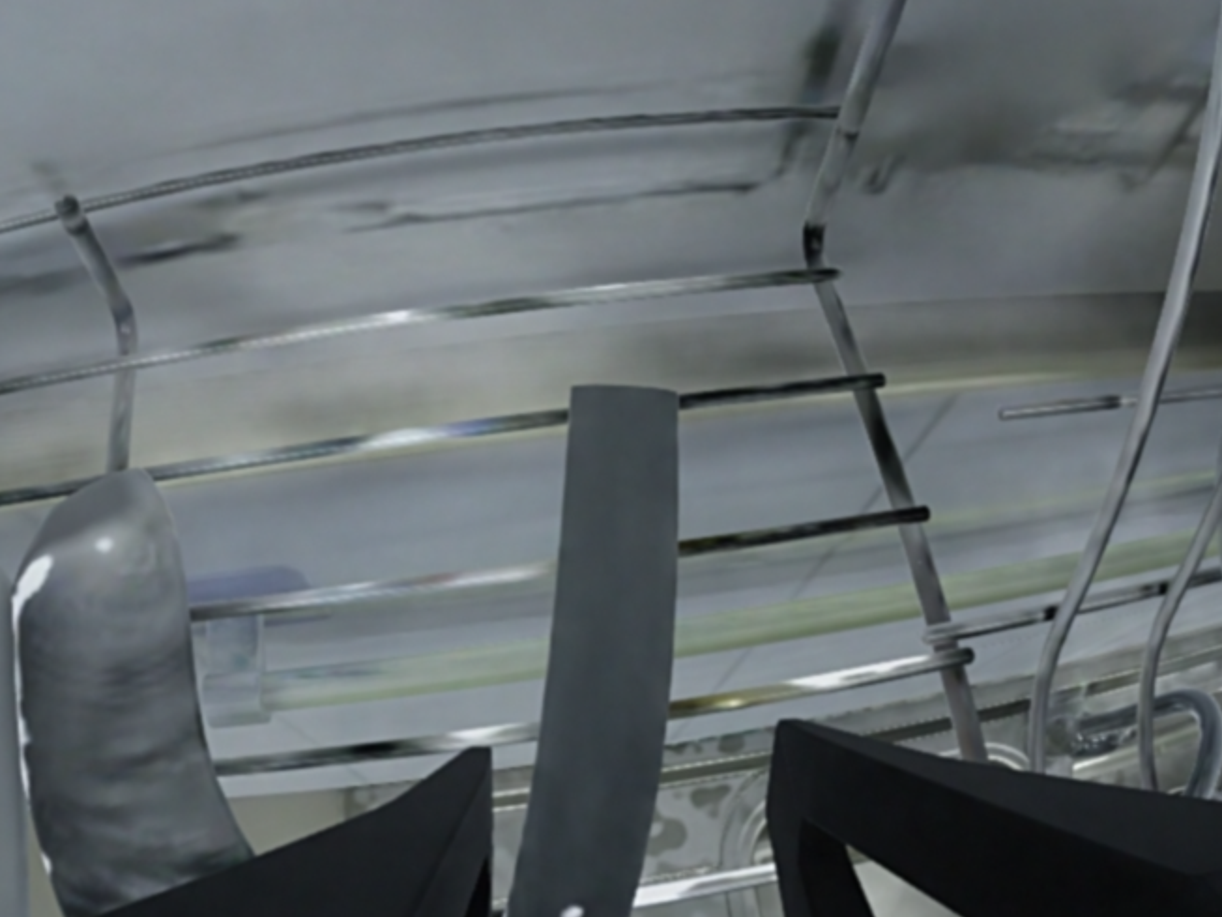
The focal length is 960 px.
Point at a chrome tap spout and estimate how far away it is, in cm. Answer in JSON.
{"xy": [1217, 732], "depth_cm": 49.8}
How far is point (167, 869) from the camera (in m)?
0.124
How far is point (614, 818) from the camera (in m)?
0.129
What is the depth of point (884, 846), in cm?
7.8
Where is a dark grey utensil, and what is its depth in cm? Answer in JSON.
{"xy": [616, 740], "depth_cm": 13.4}
